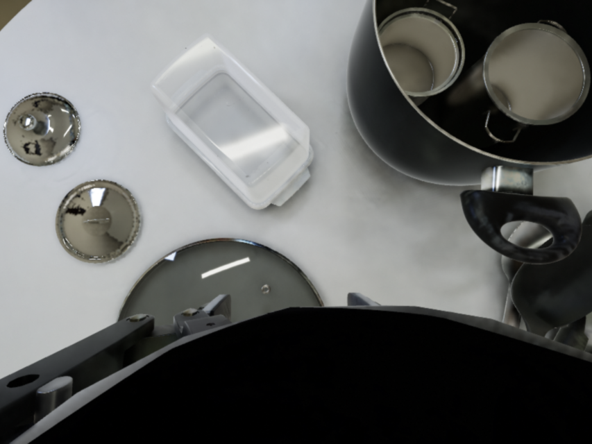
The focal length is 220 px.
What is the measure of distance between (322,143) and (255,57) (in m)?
0.138

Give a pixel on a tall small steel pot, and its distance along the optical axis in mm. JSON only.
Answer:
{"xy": [537, 84], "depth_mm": 265}

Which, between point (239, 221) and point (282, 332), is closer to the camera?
point (282, 332)

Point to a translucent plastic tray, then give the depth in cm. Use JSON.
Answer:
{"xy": [289, 184], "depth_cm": 25.0}

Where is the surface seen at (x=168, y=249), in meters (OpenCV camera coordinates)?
(-0.152, 0.033, 0.253)

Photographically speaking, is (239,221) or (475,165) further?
(239,221)

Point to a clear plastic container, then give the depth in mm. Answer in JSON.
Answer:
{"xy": [218, 100], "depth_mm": 192}

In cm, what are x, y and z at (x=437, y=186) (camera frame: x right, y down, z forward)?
(16.8, -4.3, 28.6)

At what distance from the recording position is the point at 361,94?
219 mm

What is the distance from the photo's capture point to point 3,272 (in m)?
0.234

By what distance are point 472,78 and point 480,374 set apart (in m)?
0.312

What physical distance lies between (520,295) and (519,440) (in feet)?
1.140

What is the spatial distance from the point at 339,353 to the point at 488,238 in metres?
0.199

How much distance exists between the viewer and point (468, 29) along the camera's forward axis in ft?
0.985

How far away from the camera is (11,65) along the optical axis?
25.0 cm

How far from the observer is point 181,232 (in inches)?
10.06

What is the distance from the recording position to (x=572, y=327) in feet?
0.883

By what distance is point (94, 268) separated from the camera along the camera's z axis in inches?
9.60

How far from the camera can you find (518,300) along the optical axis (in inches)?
10.69

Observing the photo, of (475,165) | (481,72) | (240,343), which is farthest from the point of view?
(481,72)
